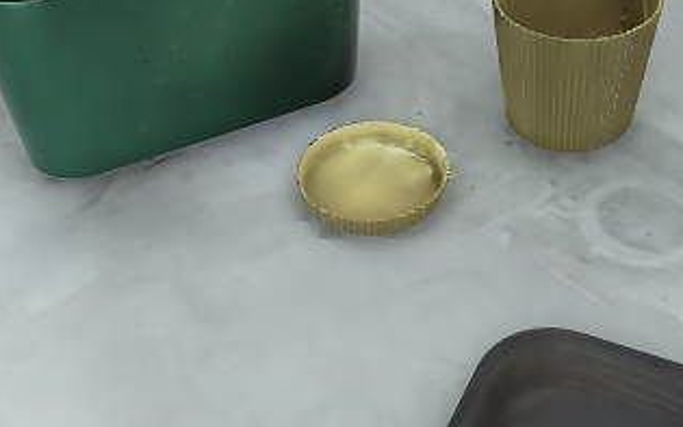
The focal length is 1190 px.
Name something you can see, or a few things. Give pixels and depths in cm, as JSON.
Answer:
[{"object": "gold flower pot", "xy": [595, 5], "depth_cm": 74.7}, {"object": "gold pot saucer", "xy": [378, 165], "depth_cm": 73.4}]

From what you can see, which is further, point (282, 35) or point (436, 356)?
point (282, 35)

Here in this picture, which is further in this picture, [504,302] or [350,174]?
[350,174]

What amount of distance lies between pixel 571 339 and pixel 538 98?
16.6 cm

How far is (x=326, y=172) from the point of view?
0.732m

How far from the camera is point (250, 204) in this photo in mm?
721

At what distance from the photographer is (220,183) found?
73.7cm

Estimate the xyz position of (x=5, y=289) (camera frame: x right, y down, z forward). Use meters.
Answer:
(-0.195, 0.044, 0.682)

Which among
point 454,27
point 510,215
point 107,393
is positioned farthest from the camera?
point 454,27

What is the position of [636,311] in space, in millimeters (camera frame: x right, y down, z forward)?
(156, 51, 643)

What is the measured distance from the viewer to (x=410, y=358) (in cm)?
62.8

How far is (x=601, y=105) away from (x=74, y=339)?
331 mm

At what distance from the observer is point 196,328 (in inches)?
25.67

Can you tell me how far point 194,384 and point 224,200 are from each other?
0.460ft

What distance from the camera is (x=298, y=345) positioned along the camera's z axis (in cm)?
63.9

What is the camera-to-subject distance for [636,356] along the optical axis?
59.4 centimetres

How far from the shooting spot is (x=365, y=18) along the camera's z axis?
2.804 feet

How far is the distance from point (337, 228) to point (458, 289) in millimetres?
81
